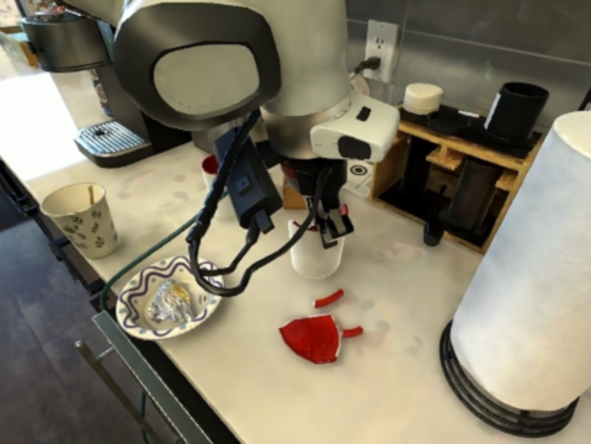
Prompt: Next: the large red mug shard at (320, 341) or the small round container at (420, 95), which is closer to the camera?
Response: The large red mug shard.

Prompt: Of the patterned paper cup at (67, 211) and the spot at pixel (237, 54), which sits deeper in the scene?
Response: The patterned paper cup at (67, 211).

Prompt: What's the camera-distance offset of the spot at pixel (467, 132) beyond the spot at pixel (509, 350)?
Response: About 212 millimeters.

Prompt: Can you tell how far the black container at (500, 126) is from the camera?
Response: About 486 millimeters.

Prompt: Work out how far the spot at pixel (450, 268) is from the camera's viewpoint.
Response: About 563 millimeters.

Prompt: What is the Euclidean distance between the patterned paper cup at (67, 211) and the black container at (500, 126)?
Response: About 719 millimeters.

